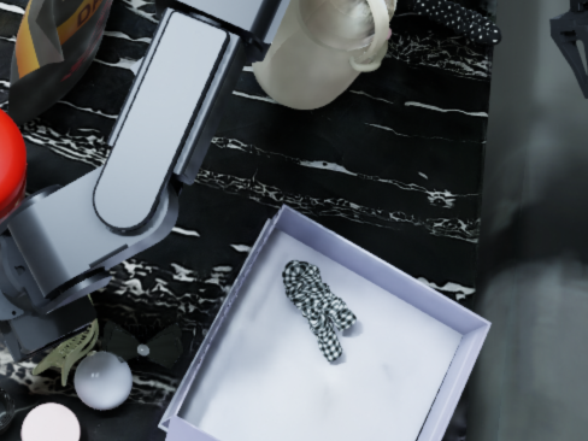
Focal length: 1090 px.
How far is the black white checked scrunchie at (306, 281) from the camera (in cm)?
100.6
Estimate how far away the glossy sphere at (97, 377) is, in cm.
96.1
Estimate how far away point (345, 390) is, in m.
1.024
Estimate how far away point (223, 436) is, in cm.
99.3
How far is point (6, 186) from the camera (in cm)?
86.5
